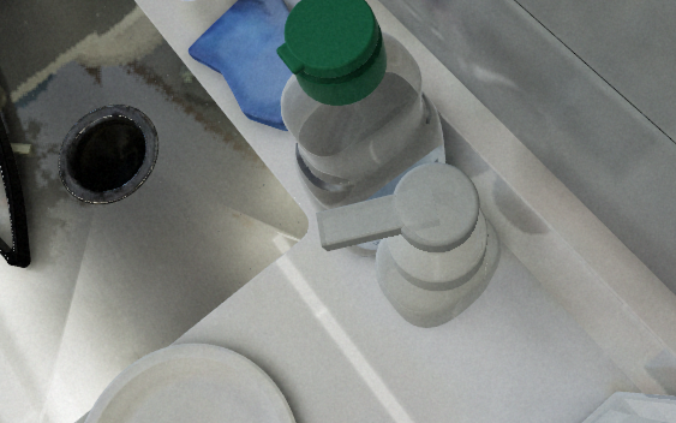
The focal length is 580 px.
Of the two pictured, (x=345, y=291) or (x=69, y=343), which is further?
(x=69, y=343)

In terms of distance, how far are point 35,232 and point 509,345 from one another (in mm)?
522

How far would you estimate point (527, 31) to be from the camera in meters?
0.215

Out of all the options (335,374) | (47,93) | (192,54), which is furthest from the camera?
(47,93)

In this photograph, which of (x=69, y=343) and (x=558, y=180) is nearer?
(x=558, y=180)

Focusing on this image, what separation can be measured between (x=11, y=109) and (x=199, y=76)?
0.362 m

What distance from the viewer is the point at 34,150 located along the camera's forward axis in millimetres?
676

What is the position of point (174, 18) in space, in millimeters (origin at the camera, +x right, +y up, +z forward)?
(-134, 158, 477)

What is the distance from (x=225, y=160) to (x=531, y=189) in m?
0.406

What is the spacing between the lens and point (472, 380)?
36.6cm

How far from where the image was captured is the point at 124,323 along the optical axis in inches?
23.58

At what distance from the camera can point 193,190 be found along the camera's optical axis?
62.7 cm

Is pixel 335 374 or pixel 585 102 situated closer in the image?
pixel 585 102

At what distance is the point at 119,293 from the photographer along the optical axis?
0.609m

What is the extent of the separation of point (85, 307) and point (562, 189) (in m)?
0.506

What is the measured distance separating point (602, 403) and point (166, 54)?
567 millimetres

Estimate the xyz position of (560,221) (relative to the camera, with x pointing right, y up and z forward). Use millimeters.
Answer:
(109, -5, 282)

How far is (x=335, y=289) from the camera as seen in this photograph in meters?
0.396

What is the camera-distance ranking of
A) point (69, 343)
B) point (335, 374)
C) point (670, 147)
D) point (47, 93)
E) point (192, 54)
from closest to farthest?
point (670, 147) < point (335, 374) < point (192, 54) < point (69, 343) < point (47, 93)

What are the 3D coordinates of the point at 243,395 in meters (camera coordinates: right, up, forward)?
(-0.062, -0.120, 0.386)

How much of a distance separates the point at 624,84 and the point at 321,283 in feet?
0.832

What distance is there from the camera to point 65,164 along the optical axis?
0.663m

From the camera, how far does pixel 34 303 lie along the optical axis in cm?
62.3
